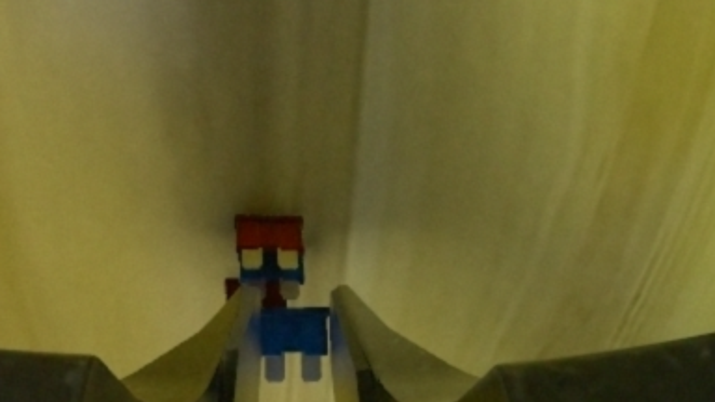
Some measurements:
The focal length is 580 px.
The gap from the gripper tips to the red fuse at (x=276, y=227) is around 2 centimetres.
